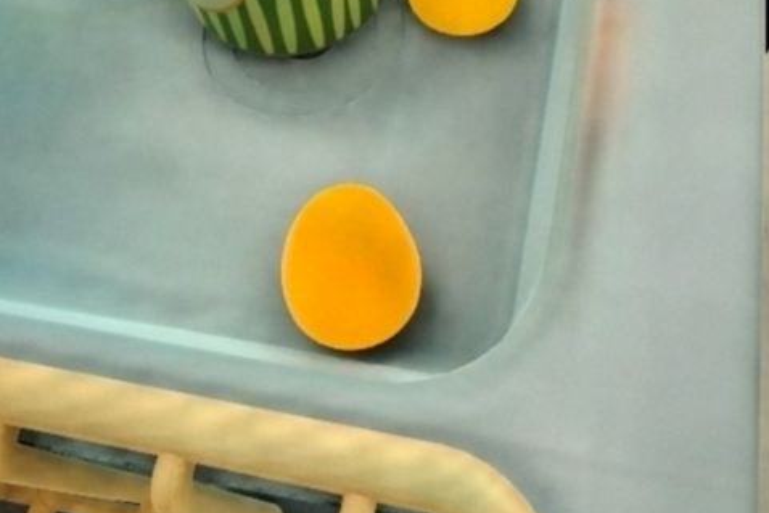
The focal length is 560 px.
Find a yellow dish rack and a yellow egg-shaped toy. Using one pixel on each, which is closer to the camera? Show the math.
Yellow dish rack: at (295, 459), depth ≈ 6.9 cm
Yellow egg-shaped toy: at (354, 306), depth ≈ 11.5 cm
Comparison: 6.9 < 11.5
Answer: yellow dish rack
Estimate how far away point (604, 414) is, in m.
0.079
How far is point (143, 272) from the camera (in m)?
0.145
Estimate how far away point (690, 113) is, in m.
0.094
